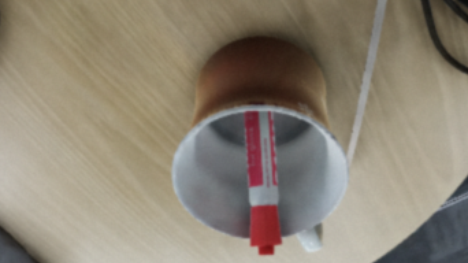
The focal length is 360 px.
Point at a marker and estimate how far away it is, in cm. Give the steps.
Location: (255, 141)
Opposite edges: (246, 159), (276, 157)
Apparent size = √((276 - 246)² + (159 - 157)²) = 30 px
Real size ≈ 1.7 cm
Distance = focal length × real size / apparent size = 360 × 1.7 / 30 = 20.4 cm
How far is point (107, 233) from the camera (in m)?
0.360
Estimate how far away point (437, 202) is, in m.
0.332
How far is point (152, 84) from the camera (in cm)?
24.8
